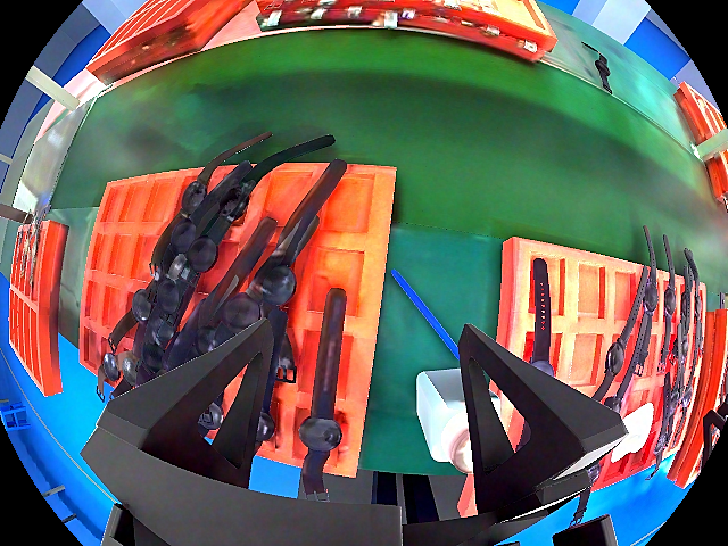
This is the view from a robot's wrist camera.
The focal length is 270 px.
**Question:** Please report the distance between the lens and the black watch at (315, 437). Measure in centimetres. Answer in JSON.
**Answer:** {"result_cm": 23.4}

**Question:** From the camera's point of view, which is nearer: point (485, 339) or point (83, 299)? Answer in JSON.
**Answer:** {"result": "point (485, 339)"}

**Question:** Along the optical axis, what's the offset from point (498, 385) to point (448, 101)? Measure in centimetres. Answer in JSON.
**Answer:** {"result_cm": 23.7}

